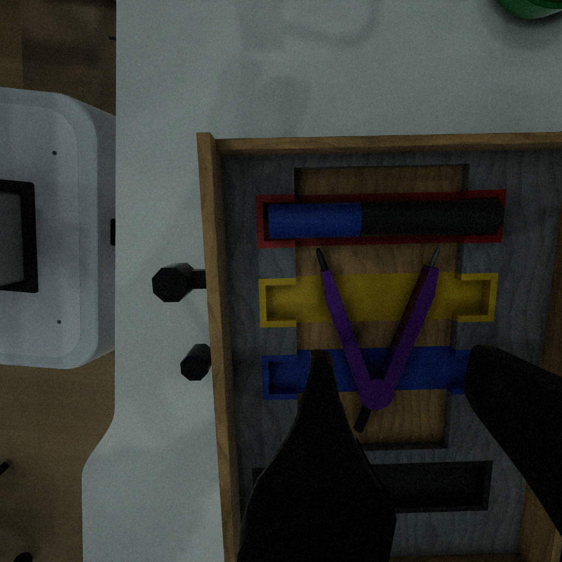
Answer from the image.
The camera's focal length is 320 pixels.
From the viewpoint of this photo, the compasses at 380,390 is 0.15 m away.
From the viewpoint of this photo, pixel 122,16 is 0.20 m away.
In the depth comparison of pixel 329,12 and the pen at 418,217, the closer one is the pen at 418,217.
